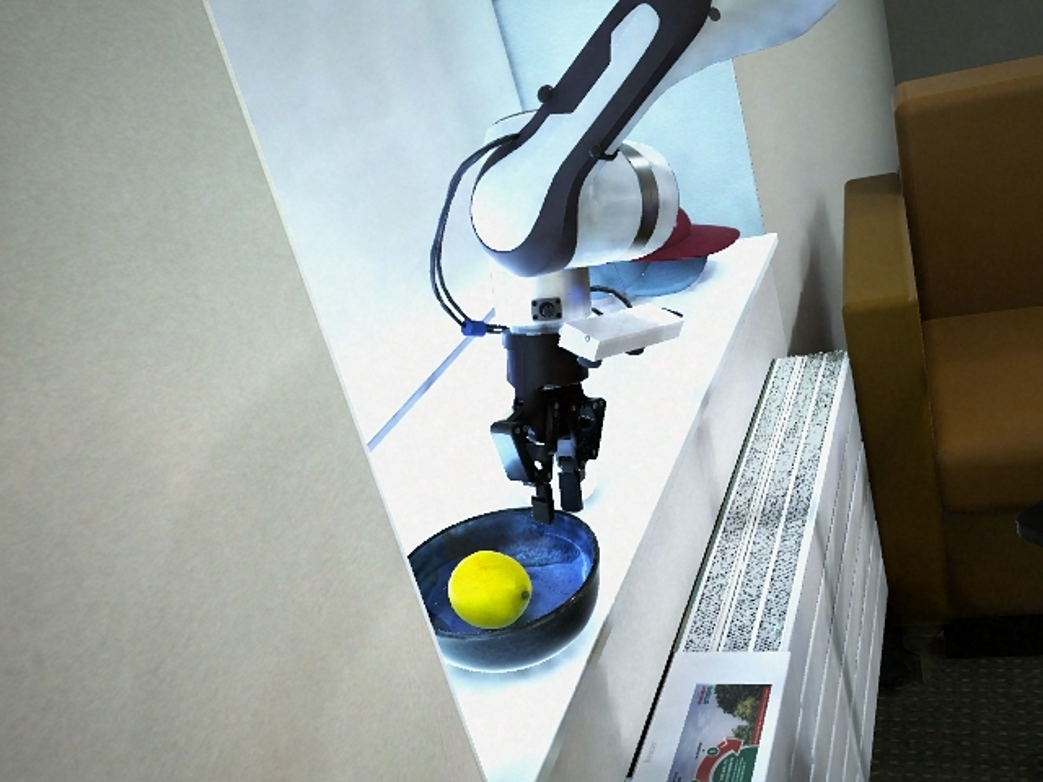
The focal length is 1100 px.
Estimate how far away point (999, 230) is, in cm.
203.1
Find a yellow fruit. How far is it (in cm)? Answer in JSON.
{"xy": [502, 593], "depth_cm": 91.8}
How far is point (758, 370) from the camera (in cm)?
165.7
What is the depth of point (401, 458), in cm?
136.7
